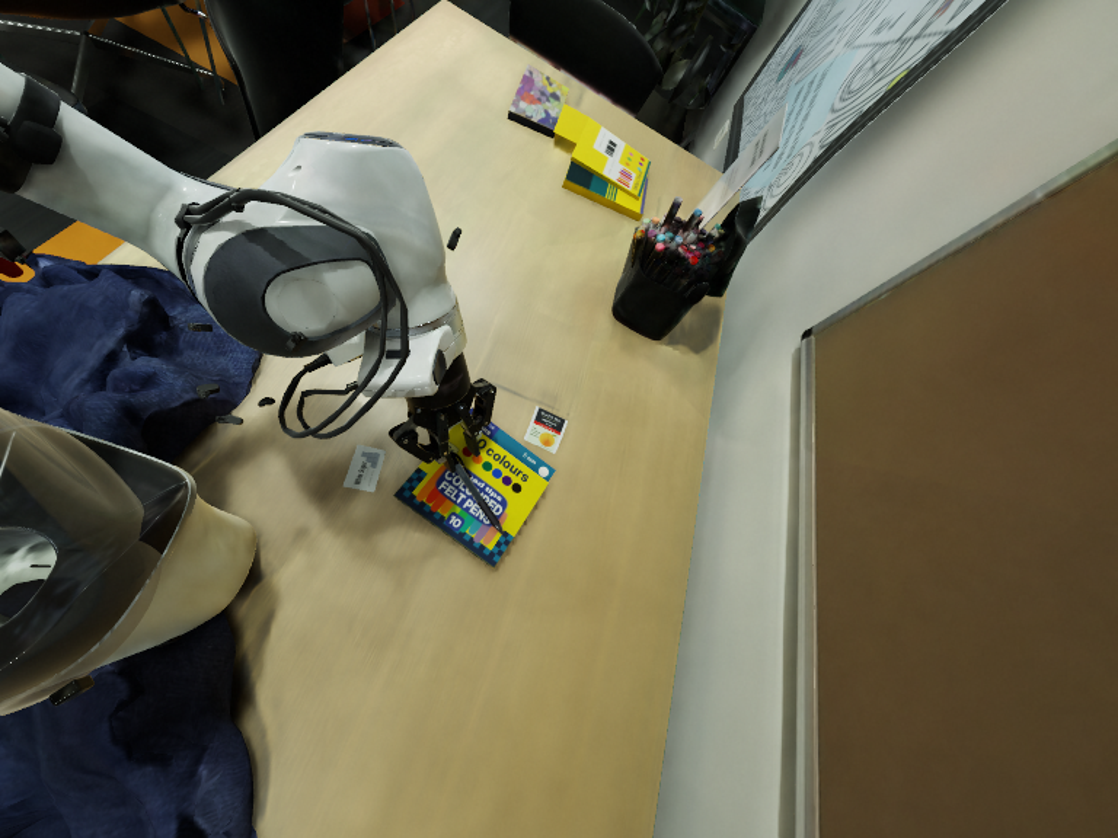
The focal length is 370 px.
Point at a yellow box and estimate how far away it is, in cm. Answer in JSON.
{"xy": [606, 191], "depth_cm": 82.0}
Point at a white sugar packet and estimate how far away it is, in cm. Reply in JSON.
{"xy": [363, 464], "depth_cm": 48.0}
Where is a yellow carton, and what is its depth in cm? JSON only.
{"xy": [622, 169], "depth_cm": 85.5}
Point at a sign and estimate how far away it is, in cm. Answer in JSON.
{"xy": [738, 168], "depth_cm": 72.6}
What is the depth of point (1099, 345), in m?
0.292
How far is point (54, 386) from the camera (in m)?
0.371
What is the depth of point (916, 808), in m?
0.278
